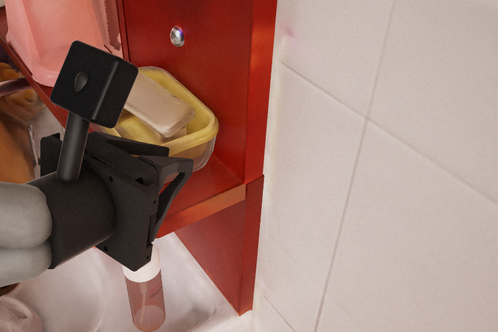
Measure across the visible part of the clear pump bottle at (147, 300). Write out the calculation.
Physical span ≈ 4.2 cm
Opposite edges: (130, 304), (163, 298)
Span in the image = √((163 - 130)² + (304 - 298)²) = 34 px
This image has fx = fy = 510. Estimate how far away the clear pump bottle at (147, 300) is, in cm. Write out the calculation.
Depth = focal length × physical span / span in the image = 510 × 4.2 / 34 = 63.0 cm
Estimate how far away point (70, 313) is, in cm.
79.7
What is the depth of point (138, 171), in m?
0.33
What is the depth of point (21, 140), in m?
0.91
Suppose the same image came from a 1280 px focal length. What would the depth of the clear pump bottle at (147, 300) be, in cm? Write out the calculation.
Depth = focal length × physical span / span in the image = 1280 × 4.2 / 34 = 158.1 cm
